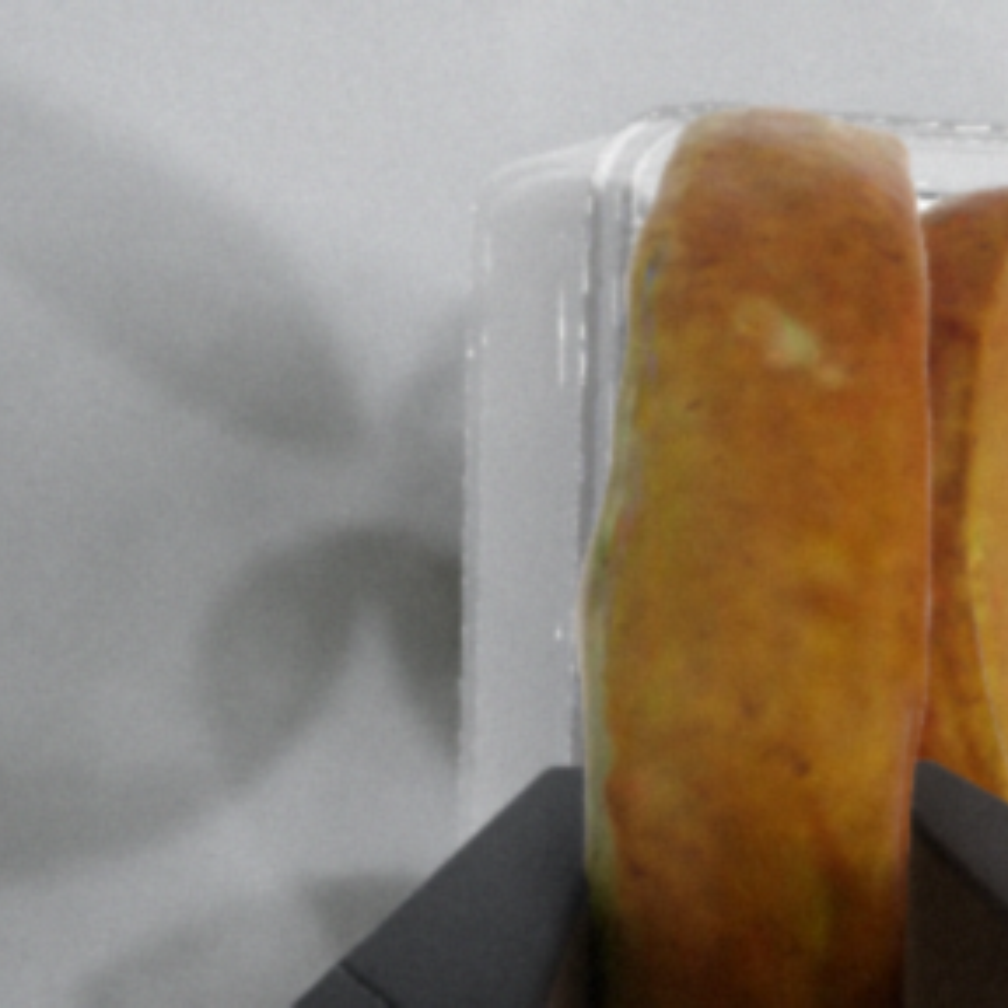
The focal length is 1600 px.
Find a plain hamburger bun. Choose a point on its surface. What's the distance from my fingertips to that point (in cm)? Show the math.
Where the fingertips would meet: at (732, 838), depth ≈ 11.1 cm
Plain hamburger bun: at (740, 327), depth ≈ 9.1 cm
Ahead = object depth − fingertip depth = 9.1 − 11.1 = -2.0 cm
Right of the fingertips ≈ -0.1 cm
Down from the fingertips ≈ -3.3 cm
Total distance = √(ahead² + right² + down²) = √((-2.0)² + (-0.1)² + (-3.3)²) = 3.9 cm
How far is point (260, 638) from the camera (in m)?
0.202
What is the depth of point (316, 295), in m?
0.197
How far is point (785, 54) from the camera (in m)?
0.218
